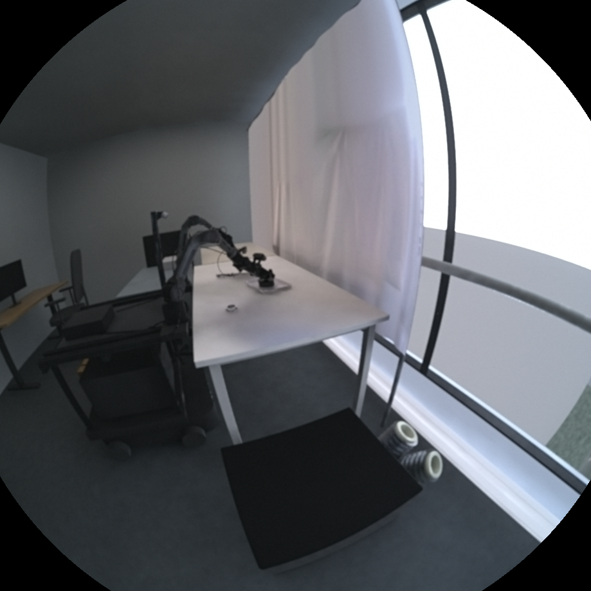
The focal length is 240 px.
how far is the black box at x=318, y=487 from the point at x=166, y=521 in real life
Roughly 30.9 in

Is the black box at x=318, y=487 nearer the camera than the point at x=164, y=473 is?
Yes

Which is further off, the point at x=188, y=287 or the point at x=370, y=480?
The point at x=188, y=287

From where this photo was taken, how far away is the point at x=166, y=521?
Roughly 24.6 in

